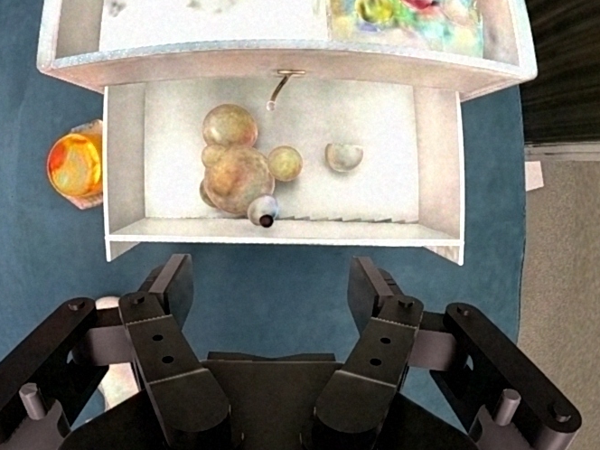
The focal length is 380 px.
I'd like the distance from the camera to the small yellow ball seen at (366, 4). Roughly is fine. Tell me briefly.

That's 0.14 metres.

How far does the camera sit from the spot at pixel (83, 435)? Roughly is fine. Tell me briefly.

That's 0.05 metres.

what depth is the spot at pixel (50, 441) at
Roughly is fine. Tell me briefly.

0.06 metres, roughly.

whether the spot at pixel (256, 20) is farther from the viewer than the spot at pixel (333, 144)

No

